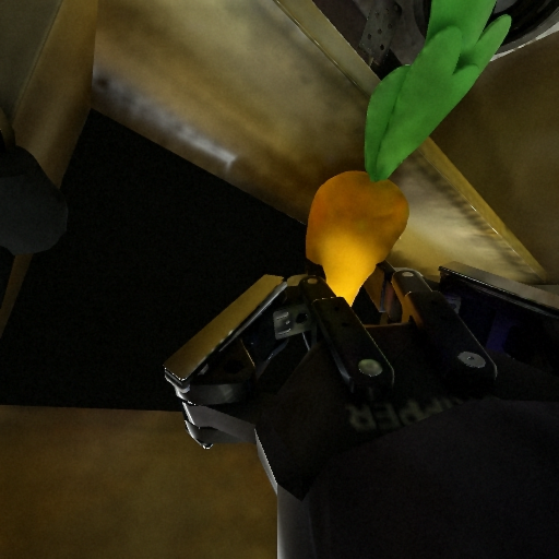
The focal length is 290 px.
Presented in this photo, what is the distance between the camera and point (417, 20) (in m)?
0.286

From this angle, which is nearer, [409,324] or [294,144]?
[409,324]

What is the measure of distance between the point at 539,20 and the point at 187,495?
1.428 ft

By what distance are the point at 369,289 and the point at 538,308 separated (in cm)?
7.1

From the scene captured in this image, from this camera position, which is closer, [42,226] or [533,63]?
[42,226]

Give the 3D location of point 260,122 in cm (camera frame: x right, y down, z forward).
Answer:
(-0.9, -7.0, 13.0)

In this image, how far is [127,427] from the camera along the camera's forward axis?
167 millimetres

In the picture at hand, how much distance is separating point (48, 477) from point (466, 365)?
0.156m

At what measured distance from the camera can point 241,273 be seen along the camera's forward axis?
22.4 cm

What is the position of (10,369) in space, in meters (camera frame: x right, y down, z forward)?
(-0.142, 0.047, 0.153)

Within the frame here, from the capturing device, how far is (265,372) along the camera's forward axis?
245mm

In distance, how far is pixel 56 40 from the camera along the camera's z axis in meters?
0.067

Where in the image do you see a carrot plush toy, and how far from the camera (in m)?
(448, 70), 0.083 m

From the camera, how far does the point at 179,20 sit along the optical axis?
0.091m

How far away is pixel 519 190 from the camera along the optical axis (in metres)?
0.257

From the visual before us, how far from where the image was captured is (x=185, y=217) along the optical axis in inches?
7.75

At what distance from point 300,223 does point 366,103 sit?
6.00 inches

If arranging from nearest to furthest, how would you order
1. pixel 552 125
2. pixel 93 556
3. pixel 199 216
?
pixel 93 556 → pixel 199 216 → pixel 552 125
